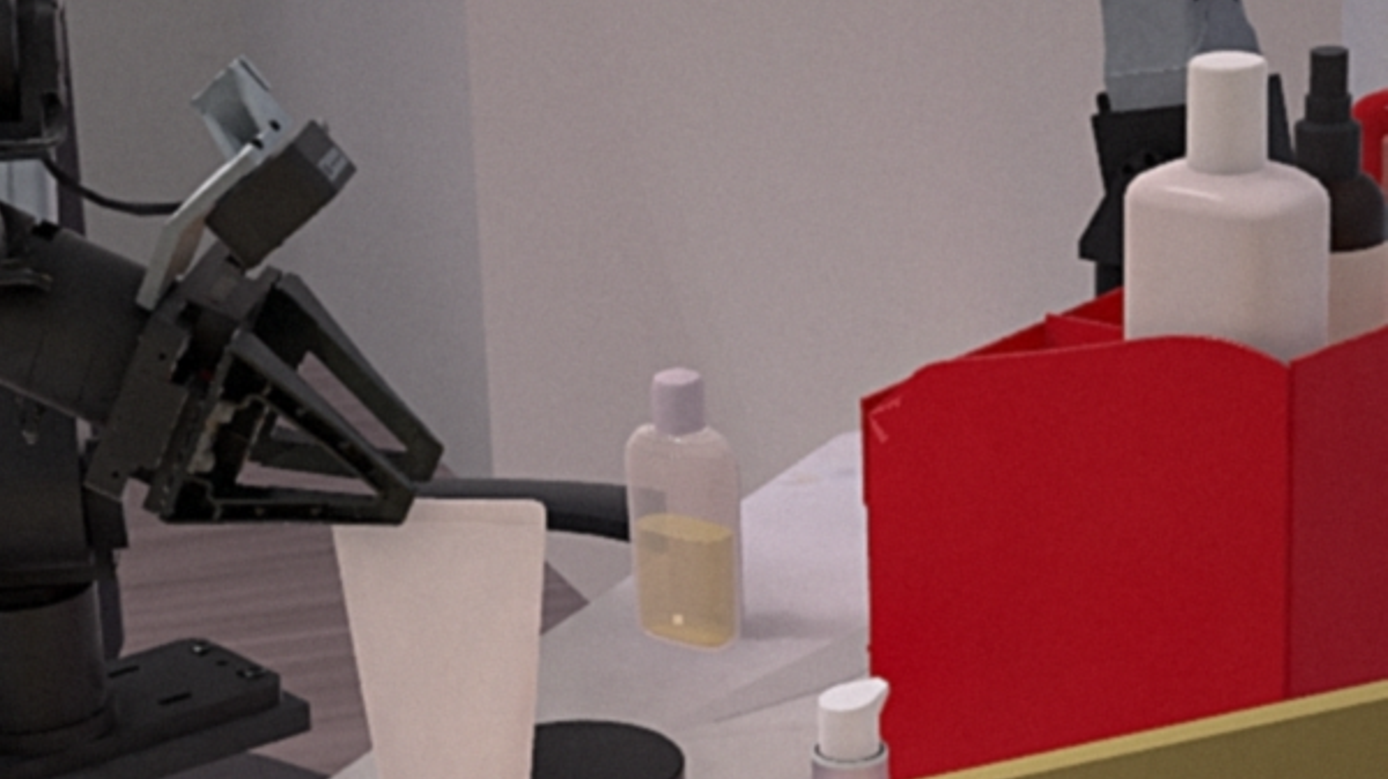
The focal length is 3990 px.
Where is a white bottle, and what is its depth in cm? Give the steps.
Position in the image: (1275, 260)
Endpoints: (1124, 258), (1327, 263)
Apparent size = sqrt((1327 - 1124)^2 + (263 - 258)^2) = 203 px
Physical size: about 6.6 cm
Distance = focal length * physical size / apparent size = 3990 * 6.6 / 203 = 129.7 cm
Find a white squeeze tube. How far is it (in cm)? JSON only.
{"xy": [484, 574], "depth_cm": 135.3}
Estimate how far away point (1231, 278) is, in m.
1.28
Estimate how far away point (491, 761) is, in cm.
136.7
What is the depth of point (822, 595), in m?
1.72
